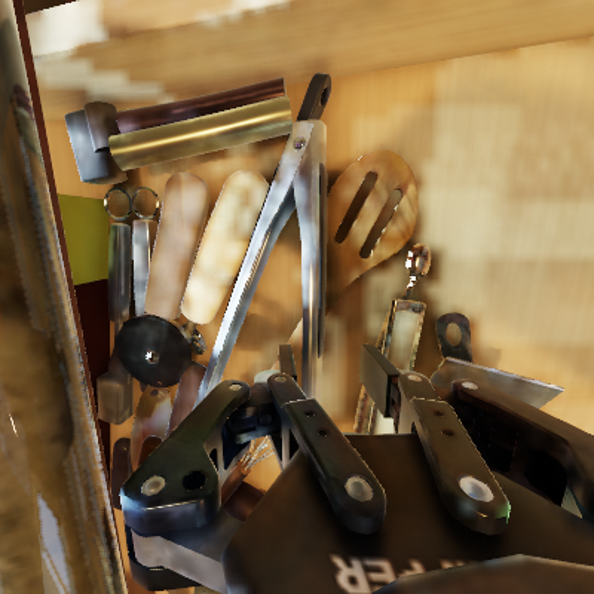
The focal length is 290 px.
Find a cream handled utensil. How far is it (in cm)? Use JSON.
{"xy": [223, 224], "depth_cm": 18.8}
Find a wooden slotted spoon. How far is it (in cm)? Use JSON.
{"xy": [337, 265], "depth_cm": 18.2}
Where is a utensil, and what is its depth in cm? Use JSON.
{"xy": [251, 109], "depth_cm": 15.7}
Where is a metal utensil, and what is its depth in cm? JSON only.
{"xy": [141, 251], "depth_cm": 21.1}
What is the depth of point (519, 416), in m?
0.093
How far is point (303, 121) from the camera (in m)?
0.159
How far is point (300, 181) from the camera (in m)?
0.163
